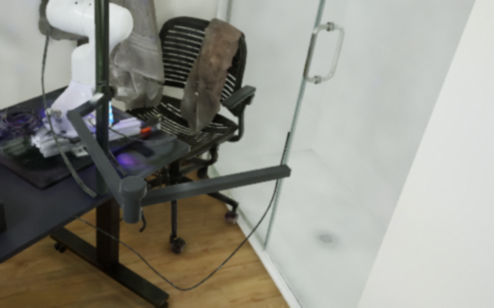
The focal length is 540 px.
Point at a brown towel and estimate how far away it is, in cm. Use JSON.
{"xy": [211, 66], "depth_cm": 242.2}
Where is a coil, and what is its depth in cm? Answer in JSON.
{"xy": [6, 132], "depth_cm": 159.3}
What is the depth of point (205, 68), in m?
2.434
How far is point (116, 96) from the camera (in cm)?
239.4
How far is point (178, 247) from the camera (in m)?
2.406
